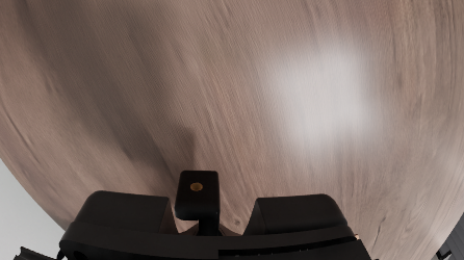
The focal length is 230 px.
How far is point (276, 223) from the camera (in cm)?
4.0
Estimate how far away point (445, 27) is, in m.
0.105
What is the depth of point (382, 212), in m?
0.209
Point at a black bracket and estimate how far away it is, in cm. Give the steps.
Position in the image: (192, 187)
Edge pixels: (174, 202), (220, 203)
Size in pixels = √((220 - 174)² + (203 - 202)²) = 46 px
Real size ≈ 2.4 cm
Depth = focal length × real size / size in pixels = 230 × 2.4 / 46 = 12.0 cm
